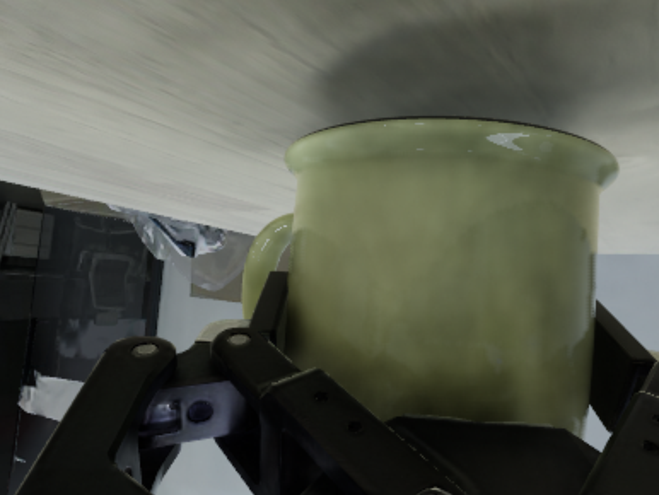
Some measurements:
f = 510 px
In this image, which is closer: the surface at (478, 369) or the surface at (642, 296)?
The surface at (478, 369), it seems.
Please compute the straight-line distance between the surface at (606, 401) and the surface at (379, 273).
6.9 centimetres
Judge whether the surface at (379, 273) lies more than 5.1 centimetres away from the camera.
yes
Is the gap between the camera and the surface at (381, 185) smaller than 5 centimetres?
no
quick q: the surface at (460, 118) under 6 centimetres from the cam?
no
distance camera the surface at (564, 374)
Estimated at 11.5 centimetres.
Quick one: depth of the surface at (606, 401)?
It's about 12.8 centimetres away.
